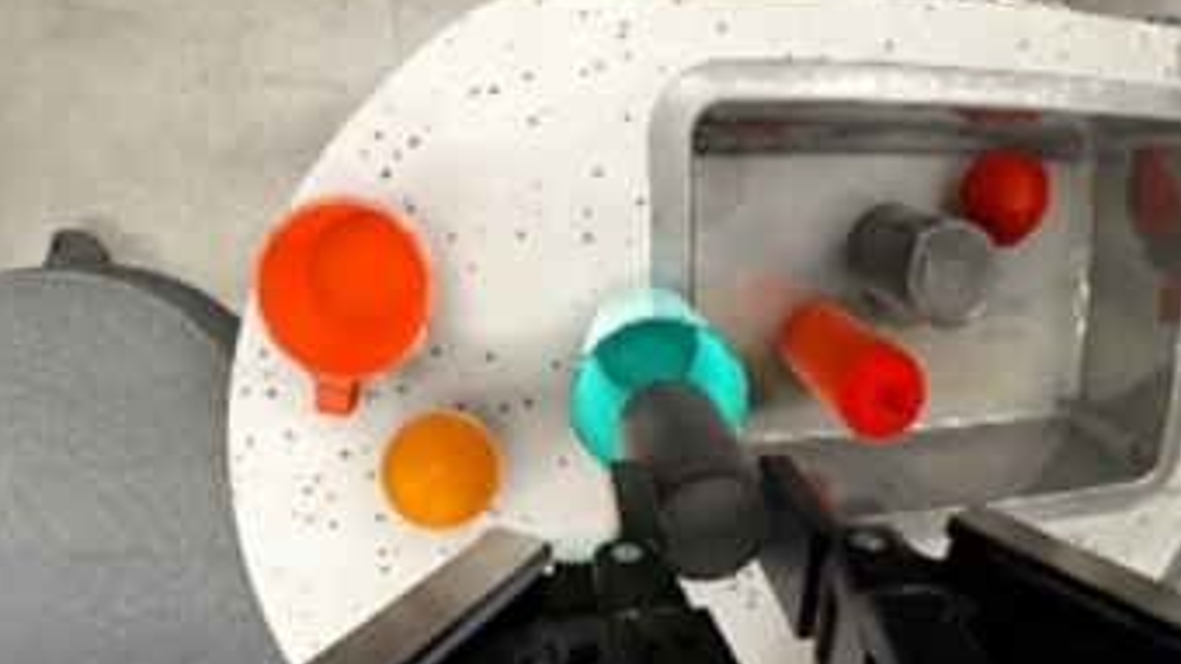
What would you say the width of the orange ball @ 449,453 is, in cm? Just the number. 4.0
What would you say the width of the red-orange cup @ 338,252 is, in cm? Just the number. 5.7
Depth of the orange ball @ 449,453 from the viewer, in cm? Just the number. 25.9
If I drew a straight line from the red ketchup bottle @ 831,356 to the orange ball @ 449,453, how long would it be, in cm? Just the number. 14.2
